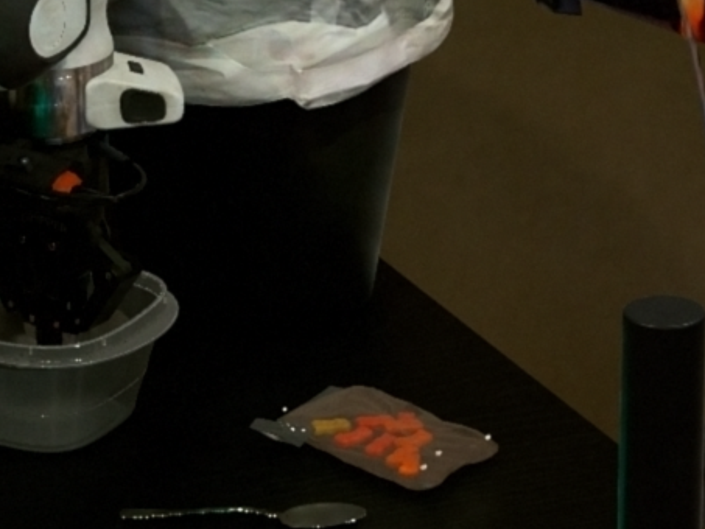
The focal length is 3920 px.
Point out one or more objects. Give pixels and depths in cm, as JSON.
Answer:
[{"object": "clear plastic bowl", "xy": [21, 394], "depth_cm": 254.1}]

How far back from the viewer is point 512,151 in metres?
3.27

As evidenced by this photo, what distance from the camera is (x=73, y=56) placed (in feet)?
8.23

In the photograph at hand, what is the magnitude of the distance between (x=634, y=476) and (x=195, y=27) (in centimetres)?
101.1

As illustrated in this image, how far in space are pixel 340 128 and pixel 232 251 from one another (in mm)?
116

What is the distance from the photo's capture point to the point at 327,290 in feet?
9.02

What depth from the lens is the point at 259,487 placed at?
2.52 meters

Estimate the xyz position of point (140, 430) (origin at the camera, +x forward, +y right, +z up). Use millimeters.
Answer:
(2607, -141, -110)

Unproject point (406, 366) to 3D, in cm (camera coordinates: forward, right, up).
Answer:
(270.3, 3.7, -7.0)

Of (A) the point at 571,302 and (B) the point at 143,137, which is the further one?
(A) the point at 571,302

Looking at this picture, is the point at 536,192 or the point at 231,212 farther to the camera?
the point at 536,192

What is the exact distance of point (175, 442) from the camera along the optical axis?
101.90 inches

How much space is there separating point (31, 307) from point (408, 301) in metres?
0.33

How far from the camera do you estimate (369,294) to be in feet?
9.21

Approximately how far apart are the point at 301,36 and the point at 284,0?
0.094 feet

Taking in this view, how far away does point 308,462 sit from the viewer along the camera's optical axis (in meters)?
2.56

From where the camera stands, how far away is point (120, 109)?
2.53 m

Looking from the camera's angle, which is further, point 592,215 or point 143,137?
point 592,215
